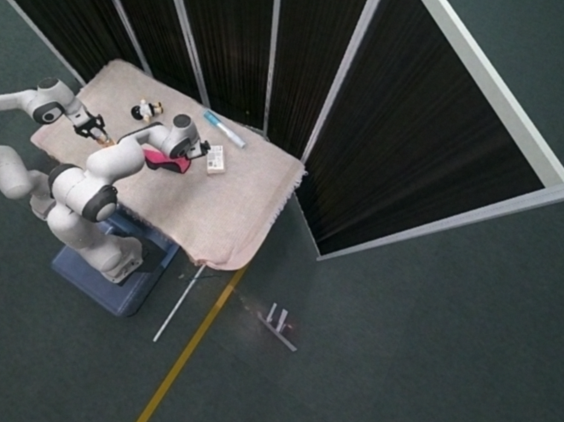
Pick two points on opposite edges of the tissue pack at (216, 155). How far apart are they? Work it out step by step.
True span ~ 14.8 cm
Opposite edges: (216, 145), (216, 173)
Span in the image = 173 - 145 = 28 px
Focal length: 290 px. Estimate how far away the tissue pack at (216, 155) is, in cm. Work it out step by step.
Distance = focal length * true span / span in the image = 290 * 14.8 / 28 = 153.3 cm
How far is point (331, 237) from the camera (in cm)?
162.4
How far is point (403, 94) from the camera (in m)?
0.72
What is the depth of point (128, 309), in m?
1.70
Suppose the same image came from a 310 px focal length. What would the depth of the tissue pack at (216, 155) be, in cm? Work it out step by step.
Distance = focal length * true span / span in the image = 310 * 14.8 / 28 = 163.9 cm
